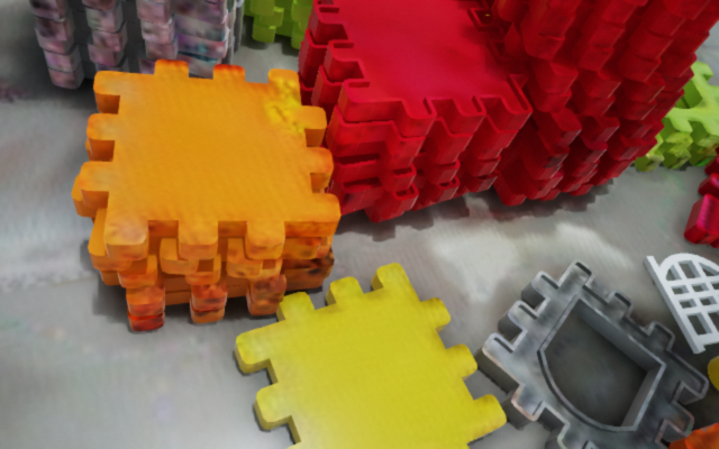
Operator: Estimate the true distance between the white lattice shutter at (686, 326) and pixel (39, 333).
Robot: 177 mm
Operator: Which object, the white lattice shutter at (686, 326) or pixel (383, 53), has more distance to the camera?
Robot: the white lattice shutter at (686, 326)
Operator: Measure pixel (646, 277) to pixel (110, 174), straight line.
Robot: 160 mm
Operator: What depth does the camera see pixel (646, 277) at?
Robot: 180 mm
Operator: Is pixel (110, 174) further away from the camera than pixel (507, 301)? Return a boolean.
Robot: false
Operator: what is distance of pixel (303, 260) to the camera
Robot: 138 mm
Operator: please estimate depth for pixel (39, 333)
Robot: 126 mm
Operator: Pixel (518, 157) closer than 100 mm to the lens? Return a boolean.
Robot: false
